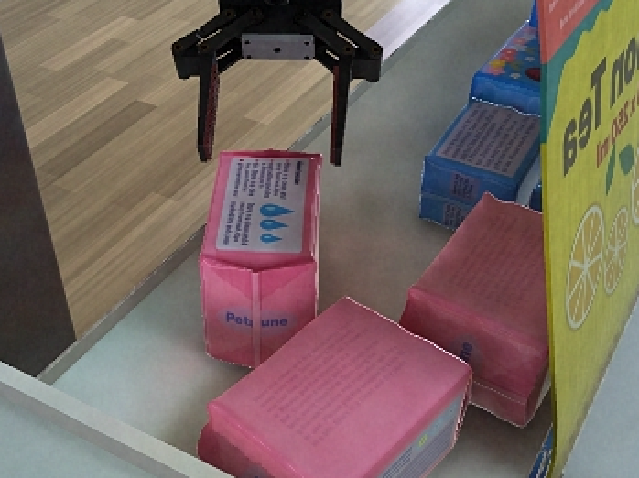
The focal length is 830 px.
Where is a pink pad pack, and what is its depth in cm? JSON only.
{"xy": [244, 312], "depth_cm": 55.7}
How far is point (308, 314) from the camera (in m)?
0.56
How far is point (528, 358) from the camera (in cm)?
50.4
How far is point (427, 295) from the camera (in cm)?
53.4
